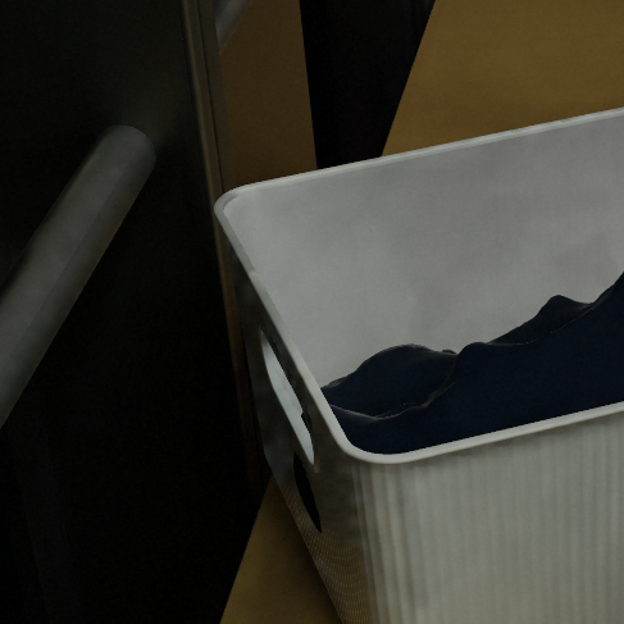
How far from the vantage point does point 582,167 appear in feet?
3.506

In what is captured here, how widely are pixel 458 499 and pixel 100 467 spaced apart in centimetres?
43.6

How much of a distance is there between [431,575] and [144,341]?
0.363 m

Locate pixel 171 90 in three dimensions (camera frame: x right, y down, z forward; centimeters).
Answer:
(-8.0, -12.5, 104.0)

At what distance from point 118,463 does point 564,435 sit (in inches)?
17.84

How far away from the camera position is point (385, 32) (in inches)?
80.03

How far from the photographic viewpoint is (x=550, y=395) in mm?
908

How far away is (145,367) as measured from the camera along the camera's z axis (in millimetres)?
1140

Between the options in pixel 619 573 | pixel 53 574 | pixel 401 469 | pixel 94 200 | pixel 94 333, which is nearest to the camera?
pixel 401 469

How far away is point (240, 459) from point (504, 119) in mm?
430

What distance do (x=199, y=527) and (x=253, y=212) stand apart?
0.265 meters

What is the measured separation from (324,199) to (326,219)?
1.3cm

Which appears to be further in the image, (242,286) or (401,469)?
(242,286)

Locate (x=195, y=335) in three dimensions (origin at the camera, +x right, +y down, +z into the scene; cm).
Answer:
(-7.1, 1.4, 112.1)

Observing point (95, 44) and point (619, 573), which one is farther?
point (95, 44)

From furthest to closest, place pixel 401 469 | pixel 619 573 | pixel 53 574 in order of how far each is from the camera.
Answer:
pixel 53 574, pixel 619 573, pixel 401 469

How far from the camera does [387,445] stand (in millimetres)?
904

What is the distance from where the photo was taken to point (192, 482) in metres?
1.180

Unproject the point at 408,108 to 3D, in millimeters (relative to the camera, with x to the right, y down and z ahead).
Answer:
(78, -166, 1493)

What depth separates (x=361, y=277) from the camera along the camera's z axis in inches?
41.76

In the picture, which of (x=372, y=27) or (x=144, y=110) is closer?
(x=144, y=110)

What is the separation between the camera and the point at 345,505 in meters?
0.837

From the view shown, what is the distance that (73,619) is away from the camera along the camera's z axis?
126.1 centimetres
